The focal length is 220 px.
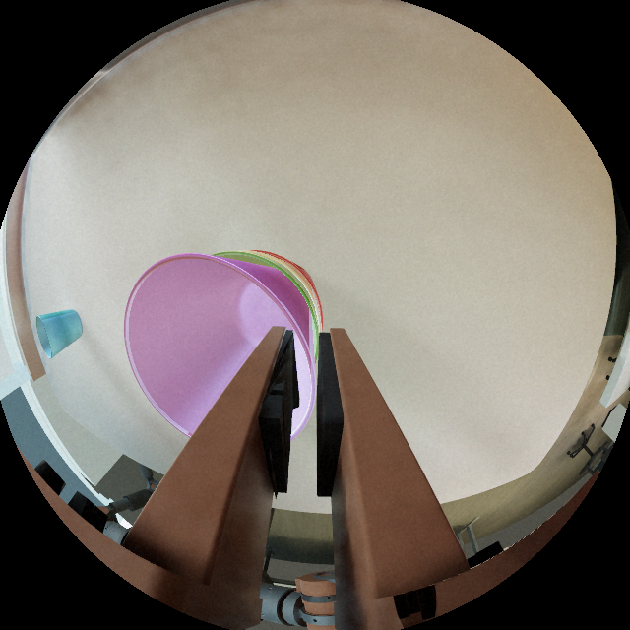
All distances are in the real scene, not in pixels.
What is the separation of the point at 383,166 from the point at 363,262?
0.298 ft

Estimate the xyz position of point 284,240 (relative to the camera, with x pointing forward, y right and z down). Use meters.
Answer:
(0.189, -0.026, -0.065)

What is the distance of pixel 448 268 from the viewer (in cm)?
18.2

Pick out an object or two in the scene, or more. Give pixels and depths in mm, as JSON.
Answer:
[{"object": "blue plastic cup", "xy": [65, 325], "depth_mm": 204}]

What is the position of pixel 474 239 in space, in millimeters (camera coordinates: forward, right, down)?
(171, 155, -73)

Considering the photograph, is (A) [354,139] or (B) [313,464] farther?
(B) [313,464]

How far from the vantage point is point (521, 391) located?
0.213m

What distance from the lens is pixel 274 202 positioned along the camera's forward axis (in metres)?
0.180

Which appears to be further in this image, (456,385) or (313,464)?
(313,464)

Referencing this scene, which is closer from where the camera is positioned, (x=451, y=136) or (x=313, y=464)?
(x=451, y=136)

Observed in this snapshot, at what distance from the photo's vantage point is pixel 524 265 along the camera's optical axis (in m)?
0.170

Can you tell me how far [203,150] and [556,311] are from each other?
0.470 m

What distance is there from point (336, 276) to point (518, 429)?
40.1 centimetres

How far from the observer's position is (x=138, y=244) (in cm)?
19.9

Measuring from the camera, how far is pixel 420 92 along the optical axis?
0.129 meters

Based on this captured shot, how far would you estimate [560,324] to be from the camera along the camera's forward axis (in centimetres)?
18.0

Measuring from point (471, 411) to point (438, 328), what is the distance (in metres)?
0.143

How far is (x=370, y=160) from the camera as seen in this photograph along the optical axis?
162mm
